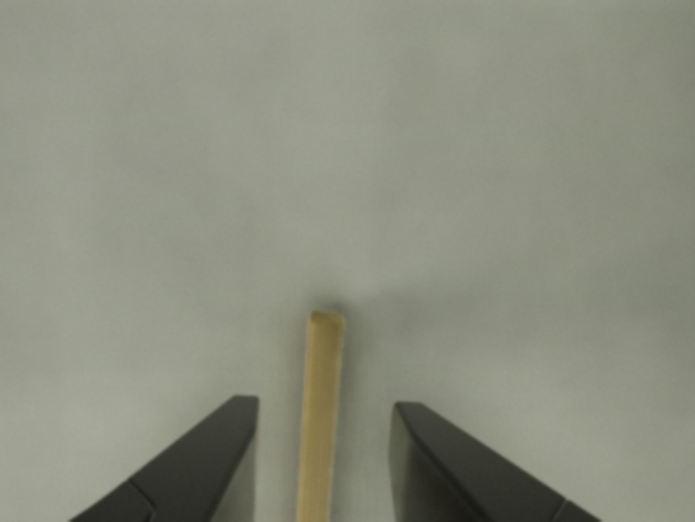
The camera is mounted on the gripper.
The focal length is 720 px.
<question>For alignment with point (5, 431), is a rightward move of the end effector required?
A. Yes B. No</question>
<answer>B</answer>
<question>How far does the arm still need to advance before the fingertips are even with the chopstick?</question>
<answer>0.4 inches</answer>
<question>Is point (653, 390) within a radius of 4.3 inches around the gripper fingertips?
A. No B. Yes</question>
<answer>B</answer>
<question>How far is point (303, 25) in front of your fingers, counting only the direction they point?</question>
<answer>0.6 inches</answer>
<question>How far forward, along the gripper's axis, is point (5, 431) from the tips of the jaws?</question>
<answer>0.6 inches</answer>
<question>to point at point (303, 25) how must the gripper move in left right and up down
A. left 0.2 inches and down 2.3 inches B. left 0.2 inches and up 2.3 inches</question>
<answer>B</answer>
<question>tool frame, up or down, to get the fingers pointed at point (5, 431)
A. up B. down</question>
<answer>B</answer>
